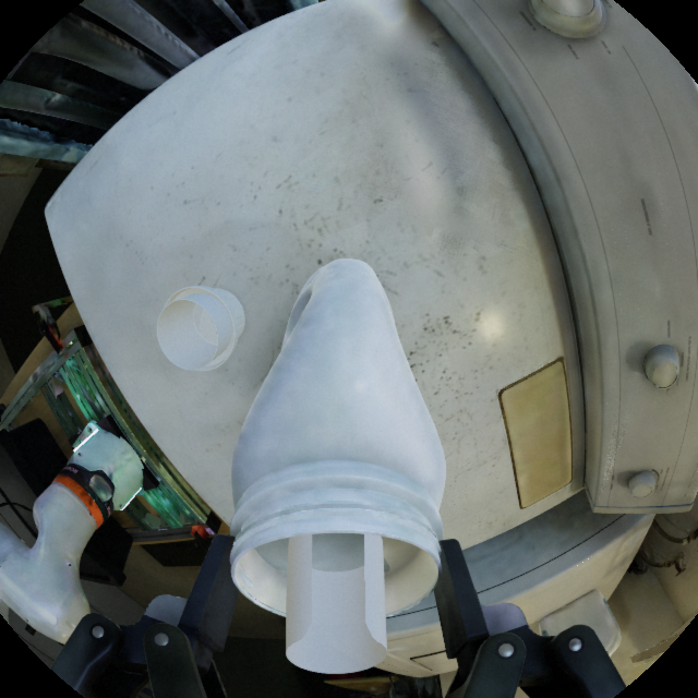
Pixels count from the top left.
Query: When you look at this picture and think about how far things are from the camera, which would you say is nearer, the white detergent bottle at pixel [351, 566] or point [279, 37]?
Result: white detergent bottle at pixel [351, 566]
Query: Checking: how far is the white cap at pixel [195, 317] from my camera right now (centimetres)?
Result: 27.0
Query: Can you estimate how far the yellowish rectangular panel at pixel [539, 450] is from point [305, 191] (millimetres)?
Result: 396
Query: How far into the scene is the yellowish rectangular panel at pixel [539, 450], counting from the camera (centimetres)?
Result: 31.8
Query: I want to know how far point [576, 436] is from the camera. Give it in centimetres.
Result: 31.5
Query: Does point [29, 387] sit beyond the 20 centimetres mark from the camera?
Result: Yes.
